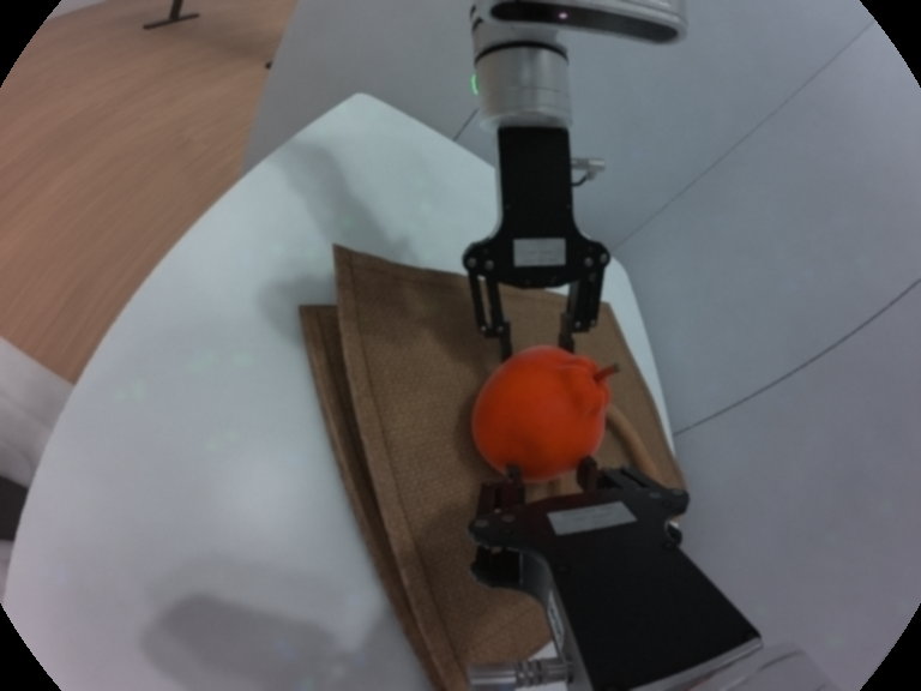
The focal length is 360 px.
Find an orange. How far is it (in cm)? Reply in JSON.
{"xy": [552, 408], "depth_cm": 17.5}
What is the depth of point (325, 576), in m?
0.16
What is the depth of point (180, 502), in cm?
13.3
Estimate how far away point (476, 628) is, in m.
0.16
